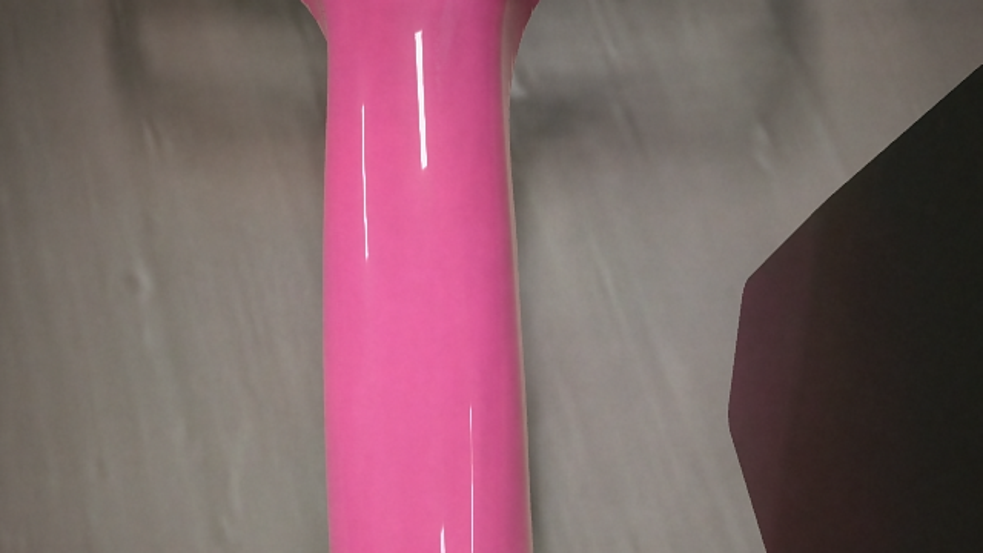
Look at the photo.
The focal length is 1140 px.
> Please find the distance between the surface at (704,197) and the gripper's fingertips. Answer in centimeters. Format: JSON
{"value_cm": 9.9}
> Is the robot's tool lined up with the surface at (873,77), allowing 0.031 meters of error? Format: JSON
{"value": false}
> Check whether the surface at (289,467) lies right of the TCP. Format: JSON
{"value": false}
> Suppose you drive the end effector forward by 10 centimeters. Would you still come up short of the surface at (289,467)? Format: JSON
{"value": false}
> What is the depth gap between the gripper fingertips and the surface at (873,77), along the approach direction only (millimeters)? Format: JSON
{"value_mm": 98}
